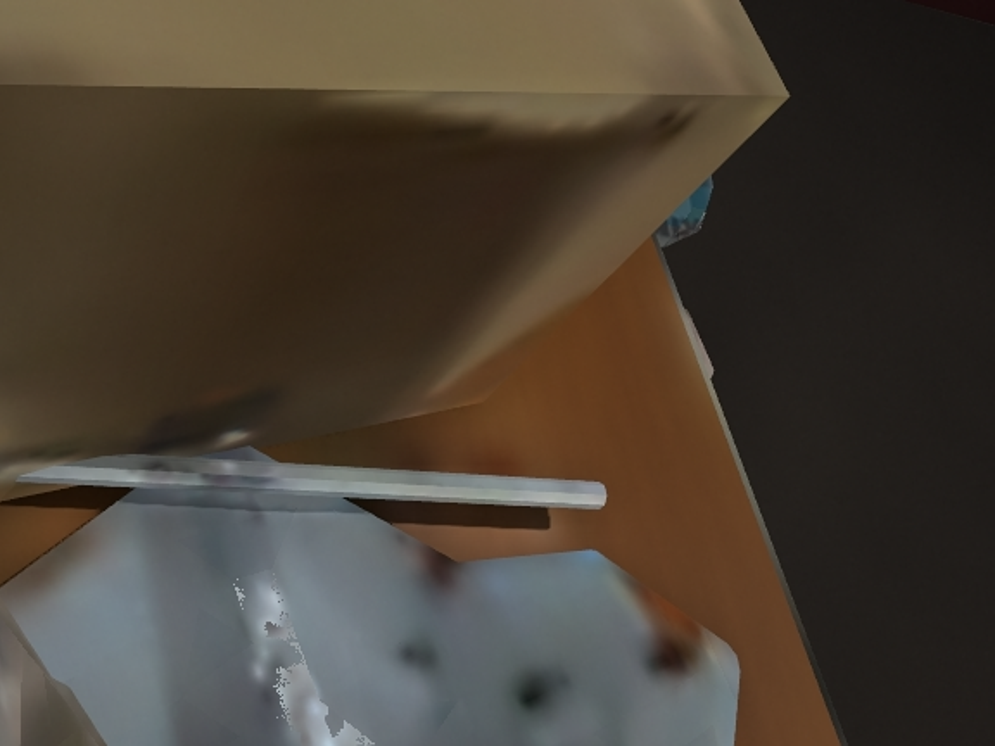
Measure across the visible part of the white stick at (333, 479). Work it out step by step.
Real span ≈ 13.2 cm
Edge pixels: (50, 466), (605, 493)
Apparent span = √((605 - 50)² + (493 - 466)²) = 556 px
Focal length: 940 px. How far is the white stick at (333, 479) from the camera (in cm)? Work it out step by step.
Depth = focal length × real span / apparent span = 940 × 13.2 / 556 = 22.3 cm
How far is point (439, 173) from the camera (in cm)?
14.4
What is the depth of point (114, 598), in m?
0.195
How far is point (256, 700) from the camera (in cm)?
19.9
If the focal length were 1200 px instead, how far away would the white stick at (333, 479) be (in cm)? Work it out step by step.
Depth = focal length × real span / apparent span = 1200 × 13.2 / 556 = 28.5 cm
